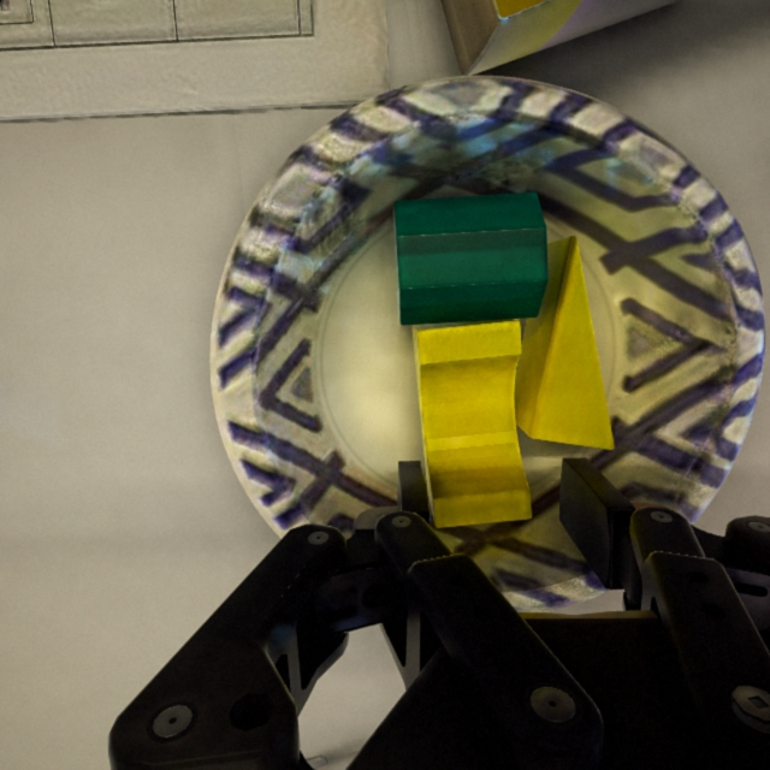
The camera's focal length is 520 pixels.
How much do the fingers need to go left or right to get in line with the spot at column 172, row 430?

4.3 in to the left

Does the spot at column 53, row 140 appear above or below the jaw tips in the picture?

above

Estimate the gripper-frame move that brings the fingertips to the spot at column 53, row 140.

5.5 in to the left, 4.2 in up, 1.1 in forward

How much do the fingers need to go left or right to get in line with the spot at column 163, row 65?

4.0 in to the left

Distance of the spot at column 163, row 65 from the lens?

6.4 in

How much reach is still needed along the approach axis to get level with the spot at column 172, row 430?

0.8 in

